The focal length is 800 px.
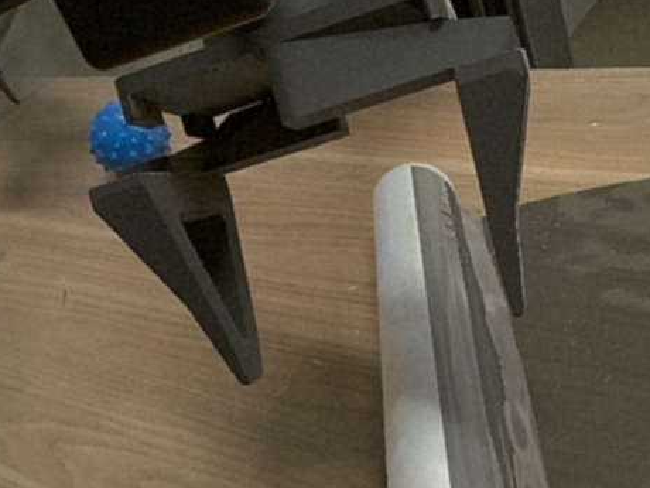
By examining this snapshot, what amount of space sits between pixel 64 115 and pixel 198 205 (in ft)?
2.010

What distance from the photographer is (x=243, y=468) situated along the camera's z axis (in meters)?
0.368

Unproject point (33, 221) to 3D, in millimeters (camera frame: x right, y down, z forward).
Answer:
(-233, -18, 664)

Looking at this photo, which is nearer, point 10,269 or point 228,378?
point 228,378

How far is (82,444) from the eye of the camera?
42.6 cm

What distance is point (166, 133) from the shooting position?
2.080ft

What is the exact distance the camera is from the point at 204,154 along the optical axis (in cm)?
28.9

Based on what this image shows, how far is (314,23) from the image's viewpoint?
22.7cm

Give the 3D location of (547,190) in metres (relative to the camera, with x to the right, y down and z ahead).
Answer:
(0.125, -0.030, 0.439)

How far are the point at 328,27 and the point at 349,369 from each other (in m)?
0.206

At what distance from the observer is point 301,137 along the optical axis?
27.8 cm

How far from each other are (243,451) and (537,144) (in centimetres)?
25.1

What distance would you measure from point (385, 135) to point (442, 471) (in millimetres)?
327

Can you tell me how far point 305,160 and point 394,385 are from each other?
28.6cm

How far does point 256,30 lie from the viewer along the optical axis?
232mm

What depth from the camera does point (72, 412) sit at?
451 mm

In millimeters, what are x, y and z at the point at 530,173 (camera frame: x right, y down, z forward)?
(120, -41, 458)

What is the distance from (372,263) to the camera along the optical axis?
45.0cm

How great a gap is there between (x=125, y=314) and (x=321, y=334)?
0.491 feet
